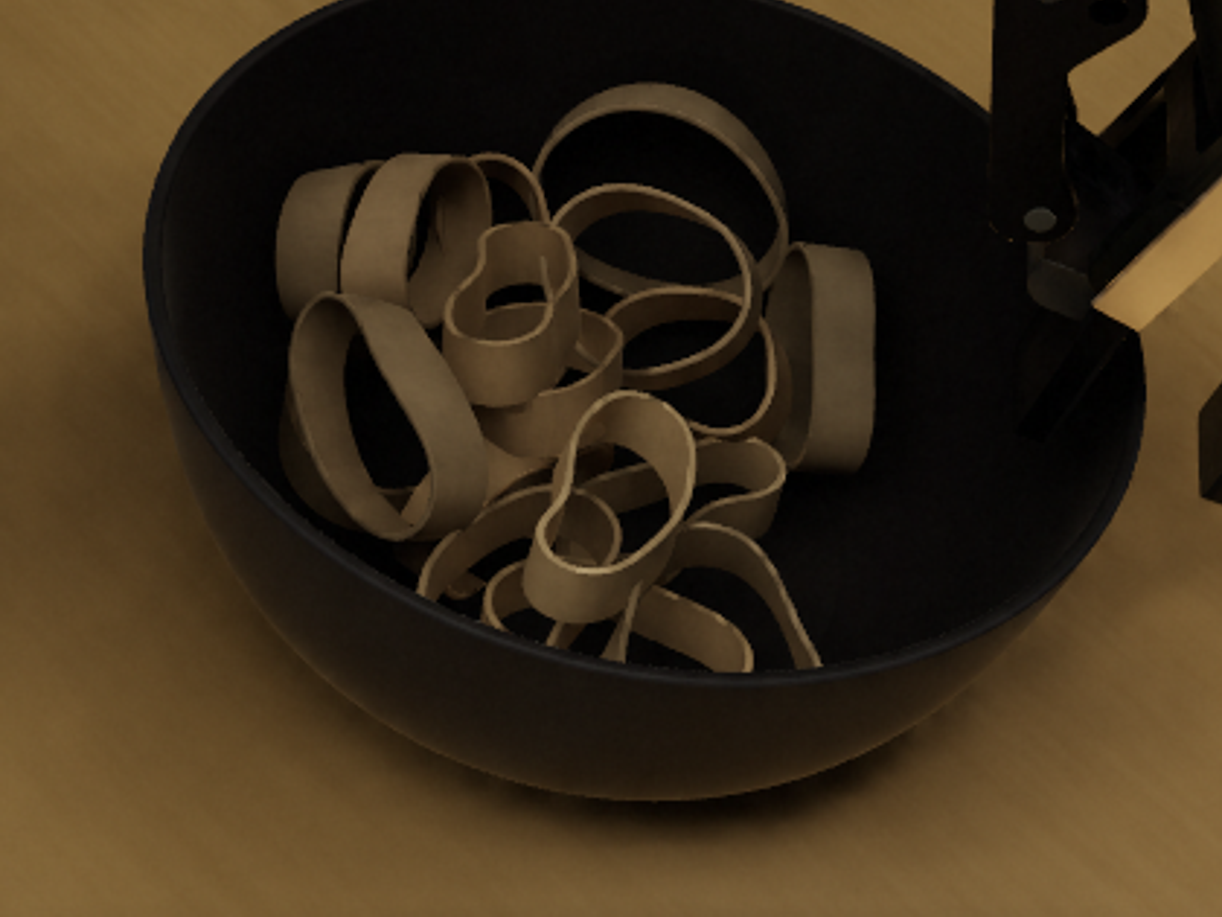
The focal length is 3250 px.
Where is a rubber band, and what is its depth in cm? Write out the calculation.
Position in the image: (624, 423)
Edge pixels: (552, 490), (677, 532)
Size in the image = √((677 − 552)² + (532 − 490)²) = 132 px
Real size ≈ 2.3 cm
Depth = focal length × real size / size in the image = 3250 × 2.3 / 132 = 56.6 cm
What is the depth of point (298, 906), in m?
0.529
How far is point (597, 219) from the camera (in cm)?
61.5
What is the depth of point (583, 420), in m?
0.563
